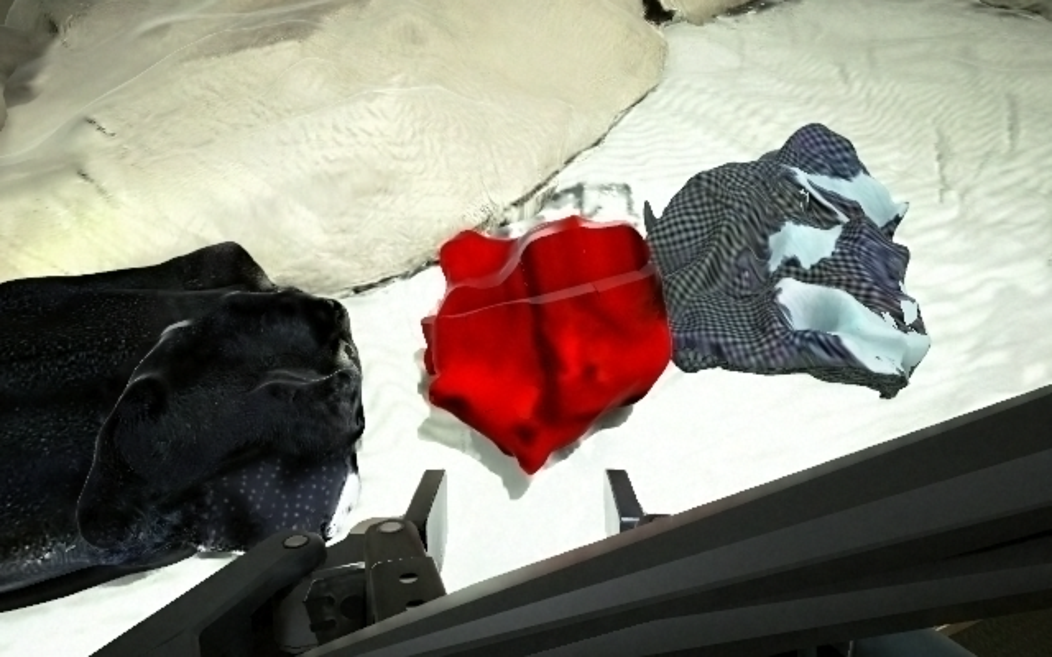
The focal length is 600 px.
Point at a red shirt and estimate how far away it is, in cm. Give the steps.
Pixel: (526, 309)
Opposite edges: (424, 363), (668, 326)
Size in the image = sqrt((668 - 424)^2 + (363 - 326)^2) = 247 px
Real size: about 17.7 cm
Distance = focal length * real size / size in the image = 600 * 17.7 / 247 = 43.0 cm
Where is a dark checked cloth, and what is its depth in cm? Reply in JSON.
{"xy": [807, 253], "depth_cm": 51.8}
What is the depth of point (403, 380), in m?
0.489
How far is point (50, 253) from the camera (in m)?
0.488
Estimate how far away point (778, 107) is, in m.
0.875
